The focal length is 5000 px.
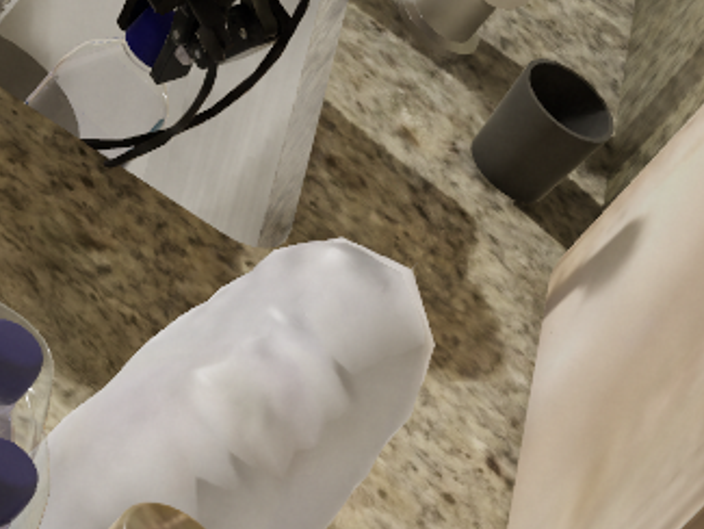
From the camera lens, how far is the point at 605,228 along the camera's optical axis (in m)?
2.561

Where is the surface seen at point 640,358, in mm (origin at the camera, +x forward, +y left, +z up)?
(2390, -138, -45)

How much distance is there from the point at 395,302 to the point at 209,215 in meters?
0.672

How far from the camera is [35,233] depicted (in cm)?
235.0

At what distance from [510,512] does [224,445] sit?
448 mm

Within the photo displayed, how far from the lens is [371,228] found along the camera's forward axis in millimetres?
2530

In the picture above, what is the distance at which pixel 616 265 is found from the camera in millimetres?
2509

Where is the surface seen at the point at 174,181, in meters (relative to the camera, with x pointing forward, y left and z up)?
(2.825, 0.100, 0.047)

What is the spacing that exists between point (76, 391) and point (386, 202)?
1.042ft

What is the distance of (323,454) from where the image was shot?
6.675 ft

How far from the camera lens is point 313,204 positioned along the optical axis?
2.512 metres

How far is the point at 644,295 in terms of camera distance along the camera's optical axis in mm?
2440

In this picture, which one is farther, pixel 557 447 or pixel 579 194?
pixel 579 194

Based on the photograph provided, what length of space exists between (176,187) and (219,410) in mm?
819

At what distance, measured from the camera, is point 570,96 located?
2.647m

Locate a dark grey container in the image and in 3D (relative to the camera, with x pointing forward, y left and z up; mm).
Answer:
[549,148], at (2605, -103, 60)

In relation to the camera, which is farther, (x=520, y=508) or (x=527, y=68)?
(x=527, y=68)

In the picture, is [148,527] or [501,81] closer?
[148,527]
